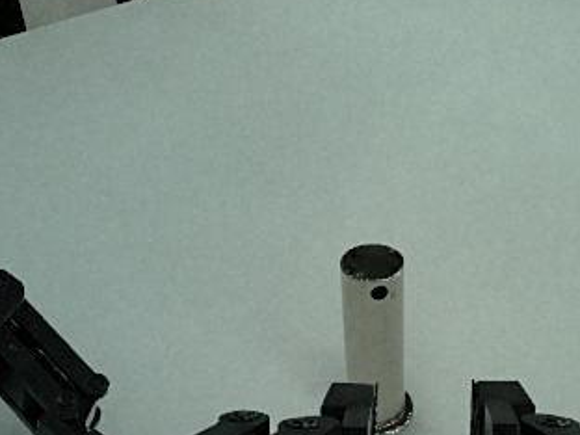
The z-distance from the camera to the surface at 527,160 is 43 centimetres.
Comparing the thick silver metal pin @ 385,329 and the surface at 264,62, the smaller distance from the camera belongs to the thick silver metal pin @ 385,329.
Between the surface at 564,380 and the surface at 432,26, the more distant from the lens is the surface at 432,26.
As for the surface at 380,69 and the surface at 536,363, the farther away is the surface at 380,69.
The camera sees the surface at 147,92 at a depth of 53 centimetres.
The distance of the thick silver metal pin @ 385,329 from the surface at 380,69 is about 31 centimetres.
